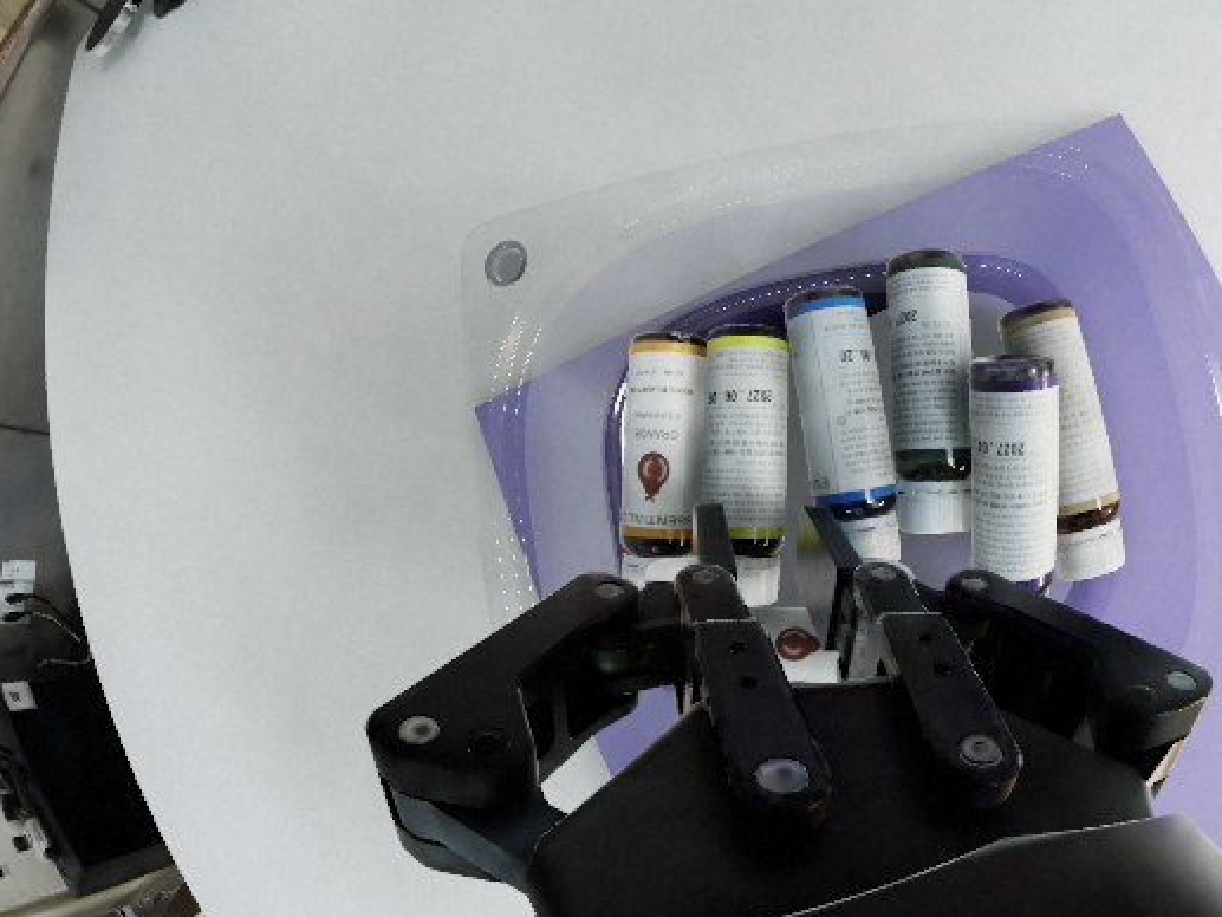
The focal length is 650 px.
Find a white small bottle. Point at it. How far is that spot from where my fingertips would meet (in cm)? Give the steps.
Where the fingertips would meet: at (758, 540), depth ≈ 16.7 cm
White small bottle: at (741, 355), depth ≈ 17.6 cm
Ahead = object depth - fingertip depth = 17.6 - 16.7 = 0.9 cm
Right of the fingertips ≈ -0.4 cm
Down from the fingertips ≈ -4.9 cm
Total distance = sqrt(ahead^2 + right^2 + down^2) = sqrt(0.9^2 + (-0.4)^2 + (-4.9)^2) = 5.0 cm
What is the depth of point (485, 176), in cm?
24.2
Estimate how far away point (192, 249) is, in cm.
29.1
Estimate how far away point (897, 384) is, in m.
0.17
